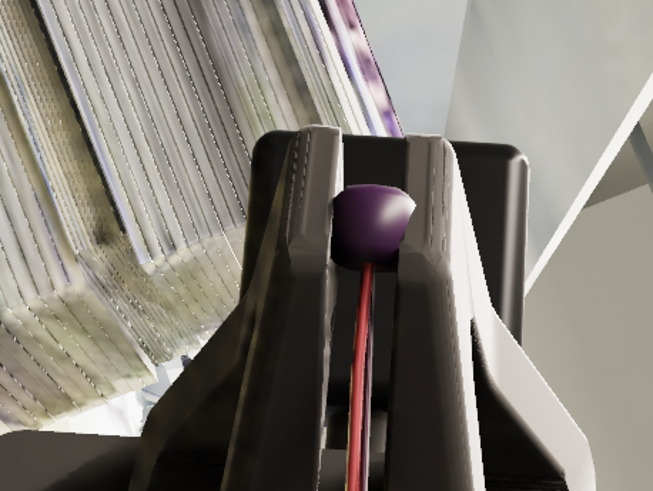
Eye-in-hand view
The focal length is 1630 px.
[request] Estimate how far from the lens the point at (265, 434) is. Tell me briefly.
[reply] 11.6 centimeters, roughly.
[request] Distance from the point at (546, 72) to the point at (265, 434)? Tell me briefly.
[reply] Best guess: 171.4 centimeters.
[request] Compare the depth of the point at (568, 4) and the point at (106, 233). Which is farther? Tell me briefly.
[reply] The point at (568, 4).
[request] Estimate the distance that separates the point at (568, 4) and the point at (106, 233). Tell me briefly.
[reply] Straight line: 86.7 centimeters.
[request] Tell me the distance from the camera to the point at (369, 291). Tell me briefly.
[reply] Approximately 11.3 centimeters.
[request] Give the depth of the point at (247, 32) relative to the camera. Tell me briefly.
[reply] 81.5 centimeters, roughly.
[request] Let me check the distance from the point at (257, 17) to the point at (247, 32). Tell me briefly.
[reply] Estimated: 0.9 centimeters.
[request] What is the depth value of the point at (257, 17)? Tell me briefly.
[reply] About 81.4 centimeters from the camera.
